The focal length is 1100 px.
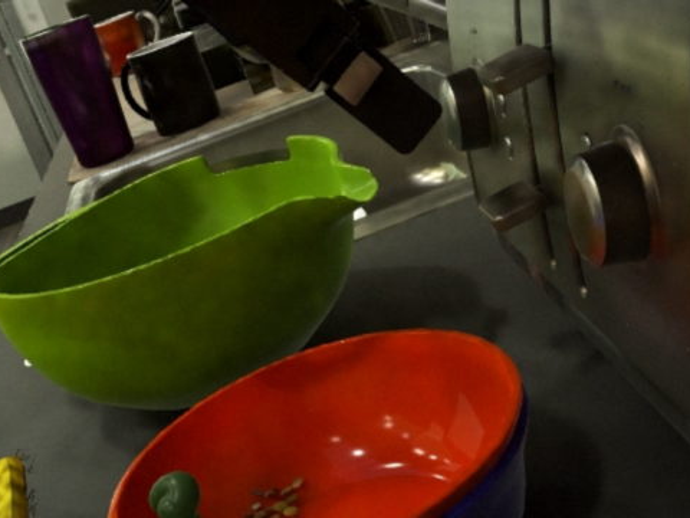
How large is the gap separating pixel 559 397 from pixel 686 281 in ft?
0.500

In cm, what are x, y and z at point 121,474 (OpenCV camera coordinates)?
(-10.2, 9.8, 49.9)

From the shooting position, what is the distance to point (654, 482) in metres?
0.362

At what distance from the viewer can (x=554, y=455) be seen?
0.396 m

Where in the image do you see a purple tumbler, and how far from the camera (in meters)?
(94, 138), 1.226 meters

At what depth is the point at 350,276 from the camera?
2.102 feet

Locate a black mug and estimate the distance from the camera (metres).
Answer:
(180, 85), 1.239 metres

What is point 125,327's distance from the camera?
1.536 ft

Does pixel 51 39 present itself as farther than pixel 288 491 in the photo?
Yes

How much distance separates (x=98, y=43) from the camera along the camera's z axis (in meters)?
1.222

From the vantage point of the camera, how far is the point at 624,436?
39.3 centimetres

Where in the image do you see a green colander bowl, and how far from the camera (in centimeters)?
(180, 253), 46.0 centimeters

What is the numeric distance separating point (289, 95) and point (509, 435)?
3.199 feet

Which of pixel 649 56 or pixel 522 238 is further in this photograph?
pixel 522 238

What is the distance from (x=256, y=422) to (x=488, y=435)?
91 mm

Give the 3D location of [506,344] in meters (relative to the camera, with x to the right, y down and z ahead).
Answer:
(0.072, 0.038, 0.491)

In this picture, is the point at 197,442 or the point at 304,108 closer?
the point at 197,442

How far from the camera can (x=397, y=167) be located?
121.7cm

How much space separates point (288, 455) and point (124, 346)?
0.329ft

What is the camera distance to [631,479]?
0.367 m
